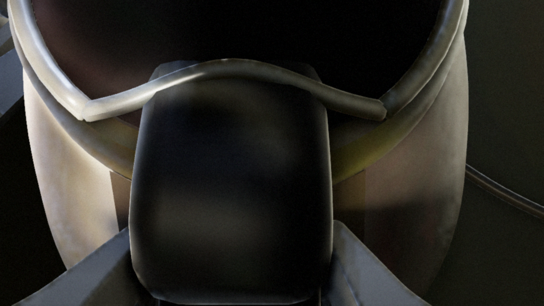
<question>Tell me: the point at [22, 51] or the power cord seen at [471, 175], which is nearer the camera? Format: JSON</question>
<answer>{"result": "point at [22, 51]"}</answer>
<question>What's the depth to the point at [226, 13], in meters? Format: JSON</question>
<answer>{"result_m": 0.108}</answer>
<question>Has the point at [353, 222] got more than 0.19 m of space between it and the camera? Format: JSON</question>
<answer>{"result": false}</answer>
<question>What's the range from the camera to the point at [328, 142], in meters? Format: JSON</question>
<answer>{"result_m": 0.099}</answer>
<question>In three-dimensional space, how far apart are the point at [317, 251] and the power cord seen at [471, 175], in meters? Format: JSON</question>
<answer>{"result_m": 0.277}</answer>
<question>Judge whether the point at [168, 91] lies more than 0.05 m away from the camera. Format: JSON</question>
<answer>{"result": true}</answer>
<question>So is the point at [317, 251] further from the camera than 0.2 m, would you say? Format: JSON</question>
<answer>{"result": false}</answer>
